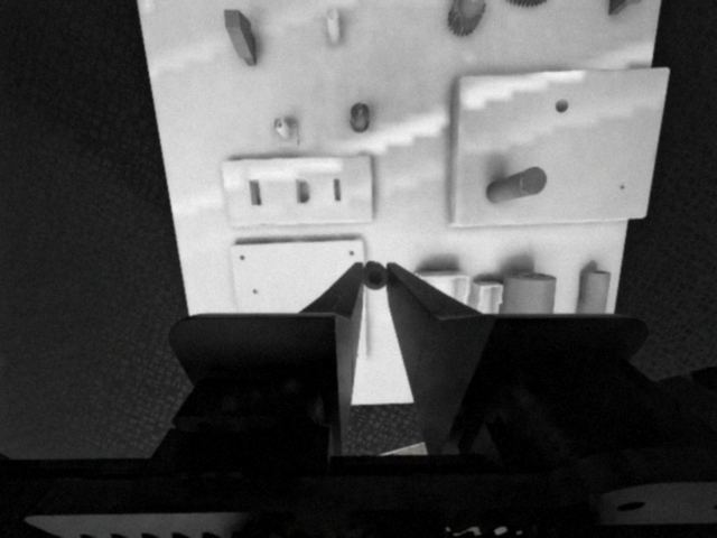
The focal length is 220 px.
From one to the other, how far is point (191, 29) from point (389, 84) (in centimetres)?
15.2

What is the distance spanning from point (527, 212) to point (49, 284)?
41.4cm

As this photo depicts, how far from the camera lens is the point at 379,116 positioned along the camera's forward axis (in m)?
0.172

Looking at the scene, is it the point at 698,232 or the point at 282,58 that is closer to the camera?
the point at 282,58

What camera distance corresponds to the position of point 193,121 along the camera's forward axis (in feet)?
0.563

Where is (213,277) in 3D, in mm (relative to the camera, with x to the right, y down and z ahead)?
(-127, 7, 191)

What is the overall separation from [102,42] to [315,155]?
18.3cm

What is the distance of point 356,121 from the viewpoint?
0.158 m

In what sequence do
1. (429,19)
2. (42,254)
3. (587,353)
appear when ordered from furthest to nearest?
(42,254) > (429,19) > (587,353)

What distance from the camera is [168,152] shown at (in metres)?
0.175

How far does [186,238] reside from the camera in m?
0.186

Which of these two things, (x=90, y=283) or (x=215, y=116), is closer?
(x=215, y=116)

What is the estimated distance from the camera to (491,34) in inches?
6.43

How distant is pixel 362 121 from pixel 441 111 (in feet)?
0.217

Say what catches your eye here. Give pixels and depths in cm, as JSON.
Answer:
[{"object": "thin grey cylinder", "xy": [595, 288], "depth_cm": 18.1}, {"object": "small grey gear", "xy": [464, 24], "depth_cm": 15.4}, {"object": "dark grey short cylinder", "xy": [513, 185], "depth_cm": 13.9}, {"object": "small grey bolt", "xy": [378, 274], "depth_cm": 10.9}, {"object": "small dark grey block", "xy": [240, 43], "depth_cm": 14.8}]

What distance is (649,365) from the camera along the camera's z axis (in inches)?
8.45

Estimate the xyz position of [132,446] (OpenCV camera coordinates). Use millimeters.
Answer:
(-231, 182, 224)

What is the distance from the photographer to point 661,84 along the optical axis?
15.7 cm
